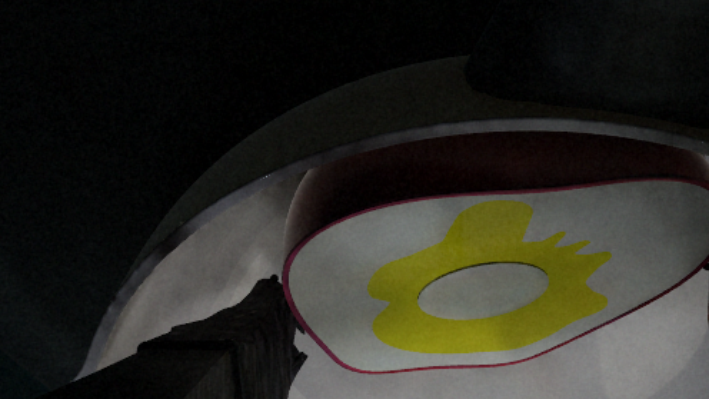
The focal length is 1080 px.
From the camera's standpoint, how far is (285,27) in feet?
0.462

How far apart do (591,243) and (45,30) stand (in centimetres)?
7.7

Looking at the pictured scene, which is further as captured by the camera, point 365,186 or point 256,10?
point 256,10

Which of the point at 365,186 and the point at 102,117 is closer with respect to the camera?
the point at 365,186

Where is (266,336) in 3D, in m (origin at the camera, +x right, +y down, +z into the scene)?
(-0.011, 0.017, 0.137)

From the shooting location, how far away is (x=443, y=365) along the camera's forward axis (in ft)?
0.512

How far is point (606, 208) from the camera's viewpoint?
0.119m

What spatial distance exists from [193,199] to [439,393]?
7.1 cm

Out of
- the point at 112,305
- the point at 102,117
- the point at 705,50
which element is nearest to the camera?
the point at 705,50

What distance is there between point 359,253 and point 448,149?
16 millimetres

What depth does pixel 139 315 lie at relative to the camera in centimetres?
15.4

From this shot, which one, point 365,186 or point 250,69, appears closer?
point 365,186

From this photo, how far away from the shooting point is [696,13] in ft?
0.342

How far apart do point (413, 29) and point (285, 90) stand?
22 millimetres

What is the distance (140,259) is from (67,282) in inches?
2.96

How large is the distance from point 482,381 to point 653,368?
0.028 metres

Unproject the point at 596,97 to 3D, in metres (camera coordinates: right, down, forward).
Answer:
(0.025, -0.011, 0.112)

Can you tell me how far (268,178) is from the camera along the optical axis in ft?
0.389

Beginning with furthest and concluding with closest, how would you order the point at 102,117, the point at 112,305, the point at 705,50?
the point at 102,117 → the point at 112,305 → the point at 705,50

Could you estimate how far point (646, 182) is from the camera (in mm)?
115

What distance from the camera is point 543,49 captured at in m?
0.110

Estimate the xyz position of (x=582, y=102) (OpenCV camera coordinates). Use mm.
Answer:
(24, -10, 113)

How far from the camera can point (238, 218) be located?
156 millimetres
